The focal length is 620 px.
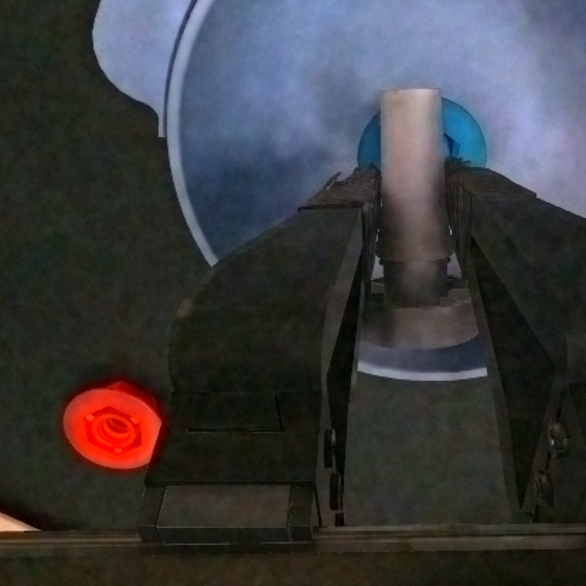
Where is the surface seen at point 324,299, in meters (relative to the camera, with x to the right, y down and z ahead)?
(0.004, 0.001, 0.081)

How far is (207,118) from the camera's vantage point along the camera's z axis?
6.03 inches

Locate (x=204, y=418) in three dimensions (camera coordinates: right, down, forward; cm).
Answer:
(-1.0, 1.5, 7.9)

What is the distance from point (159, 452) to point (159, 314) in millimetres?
156

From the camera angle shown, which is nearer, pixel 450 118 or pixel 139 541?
pixel 139 541

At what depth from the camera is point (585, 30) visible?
0.15 meters

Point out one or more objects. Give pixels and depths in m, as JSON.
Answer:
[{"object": "red ring", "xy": [116, 422], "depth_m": 0.252}]

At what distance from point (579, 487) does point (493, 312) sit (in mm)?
49

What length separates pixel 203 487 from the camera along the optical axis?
2.88 inches

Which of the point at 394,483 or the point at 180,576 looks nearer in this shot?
the point at 180,576

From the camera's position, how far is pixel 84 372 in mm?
246

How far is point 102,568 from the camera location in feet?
0.23

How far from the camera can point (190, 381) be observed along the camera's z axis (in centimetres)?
8.1

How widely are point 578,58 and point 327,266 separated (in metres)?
0.11

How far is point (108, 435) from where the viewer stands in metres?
0.25

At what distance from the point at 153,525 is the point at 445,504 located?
0.685 feet

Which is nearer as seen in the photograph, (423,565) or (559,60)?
(423,565)

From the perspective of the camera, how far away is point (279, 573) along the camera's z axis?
0.217ft
